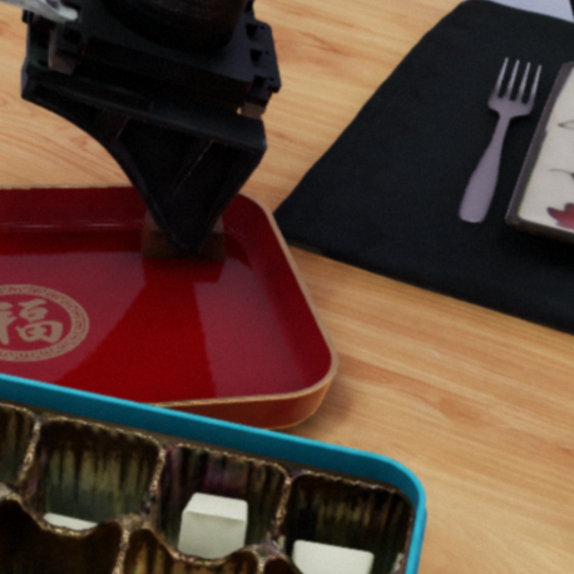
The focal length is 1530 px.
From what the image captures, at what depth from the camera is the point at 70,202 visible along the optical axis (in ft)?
2.34

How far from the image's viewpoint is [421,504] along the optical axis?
49.1 centimetres

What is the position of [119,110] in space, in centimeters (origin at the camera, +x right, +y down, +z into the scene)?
(-6.5, -6.9, 60.8)

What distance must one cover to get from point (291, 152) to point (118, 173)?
3.82 inches

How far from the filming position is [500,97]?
0.90 m

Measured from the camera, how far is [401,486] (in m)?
0.51

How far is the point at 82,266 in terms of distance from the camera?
0.69 meters

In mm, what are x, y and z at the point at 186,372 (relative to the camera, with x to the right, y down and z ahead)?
(-41, 35, 632)

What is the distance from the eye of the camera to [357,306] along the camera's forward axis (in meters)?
0.70

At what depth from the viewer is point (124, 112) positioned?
0.61 meters

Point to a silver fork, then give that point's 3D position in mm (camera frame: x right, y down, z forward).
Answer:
(484,191), at (102, -50, 792)

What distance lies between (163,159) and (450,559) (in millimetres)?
210

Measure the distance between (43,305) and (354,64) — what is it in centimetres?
32.7

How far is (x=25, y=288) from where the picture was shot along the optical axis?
2.194 ft
